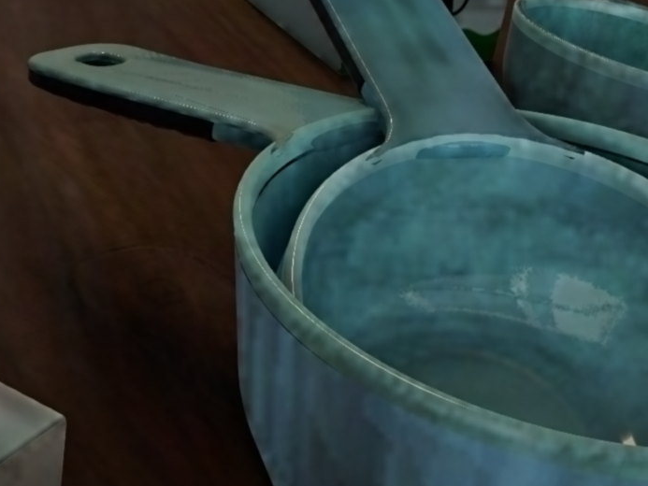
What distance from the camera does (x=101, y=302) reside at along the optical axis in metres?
0.277

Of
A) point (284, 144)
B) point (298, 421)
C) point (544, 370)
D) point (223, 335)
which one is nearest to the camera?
point (298, 421)

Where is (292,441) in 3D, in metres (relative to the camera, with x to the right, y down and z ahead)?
(-0.004, 0.025, 0.194)

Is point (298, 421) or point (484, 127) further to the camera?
point (484, 127)

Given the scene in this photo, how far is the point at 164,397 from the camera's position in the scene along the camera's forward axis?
0.840ft

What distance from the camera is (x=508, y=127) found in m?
0.239

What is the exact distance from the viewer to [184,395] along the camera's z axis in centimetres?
25.8

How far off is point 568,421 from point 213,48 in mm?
177

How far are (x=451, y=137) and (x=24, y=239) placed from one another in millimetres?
97

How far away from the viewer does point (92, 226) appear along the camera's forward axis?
30.0cm

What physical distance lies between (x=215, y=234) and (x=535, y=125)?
0.083 m

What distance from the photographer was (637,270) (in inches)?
9.72

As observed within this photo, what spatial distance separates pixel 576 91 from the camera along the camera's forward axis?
1.071 ft

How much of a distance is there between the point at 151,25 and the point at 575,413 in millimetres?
190

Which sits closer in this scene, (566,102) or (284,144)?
(284,144)

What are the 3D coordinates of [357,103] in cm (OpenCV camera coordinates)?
(0.5, -2.2, 24.3)

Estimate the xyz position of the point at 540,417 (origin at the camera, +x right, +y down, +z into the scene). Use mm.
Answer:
(34, 27, 241)

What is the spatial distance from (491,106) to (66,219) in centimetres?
9.8

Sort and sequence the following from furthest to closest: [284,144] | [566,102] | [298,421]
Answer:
[566,102] → [284,144] → [298,421]

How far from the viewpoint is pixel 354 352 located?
17.7 centimetres

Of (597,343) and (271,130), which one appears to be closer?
(271,130)

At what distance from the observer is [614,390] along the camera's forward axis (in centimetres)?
24.6

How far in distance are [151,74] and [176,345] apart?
1.89 inches
